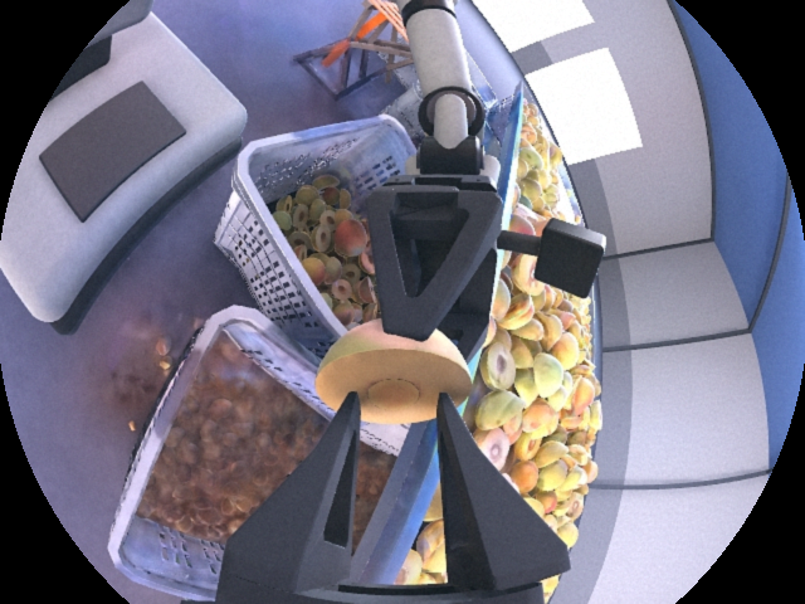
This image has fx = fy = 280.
State whether the light grey plastic basket seen at 288,356 appears left or right of the gripper. Tell me briefly. Answer: Left, judging by the image.
What's the along-axis gap between the gripper tips and the light grey plastic basket seen at 288,356? Answer in a sentence. Answer: The light grey plastic basket seen at 288,356 is 5.5 inches ahead.
